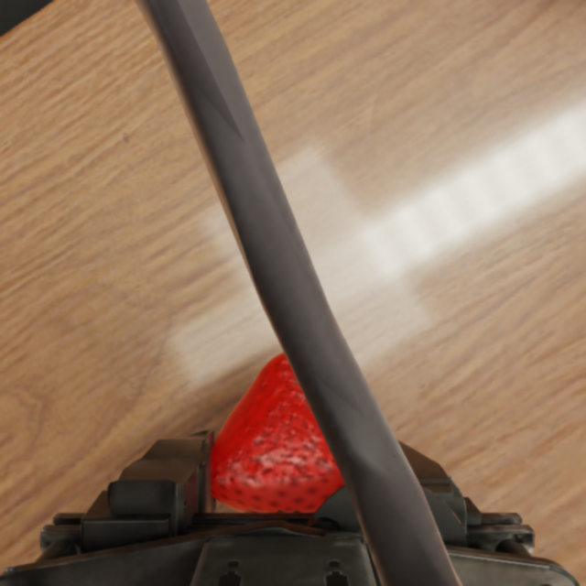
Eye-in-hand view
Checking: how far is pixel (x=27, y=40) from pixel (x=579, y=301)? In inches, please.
8.7 in
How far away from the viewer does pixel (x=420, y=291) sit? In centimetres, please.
22.4 cm
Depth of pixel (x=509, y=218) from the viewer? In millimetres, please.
224 mm
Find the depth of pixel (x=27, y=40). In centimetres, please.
22.3 cm
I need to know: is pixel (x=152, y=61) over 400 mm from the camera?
no
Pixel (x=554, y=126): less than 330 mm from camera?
yes
